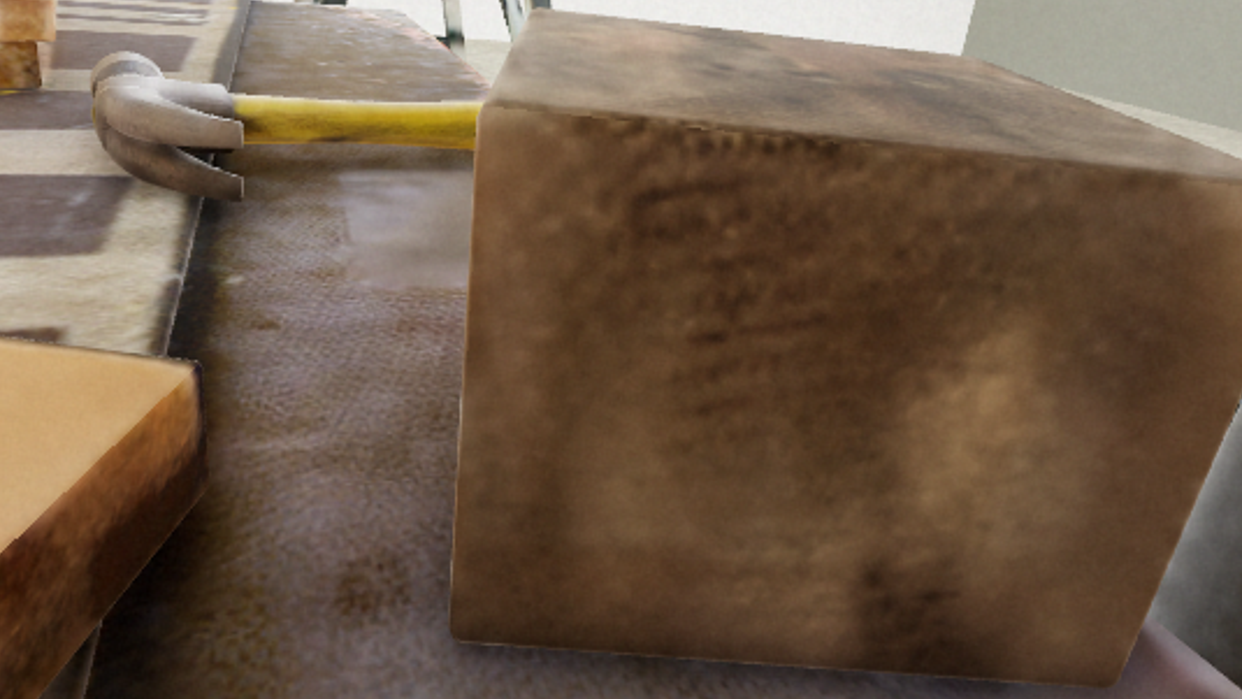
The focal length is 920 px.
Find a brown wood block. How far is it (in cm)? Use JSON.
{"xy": [871, 282], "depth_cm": 9.0}
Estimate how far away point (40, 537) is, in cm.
8.6
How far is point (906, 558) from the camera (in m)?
0.10
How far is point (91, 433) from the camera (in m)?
0.10
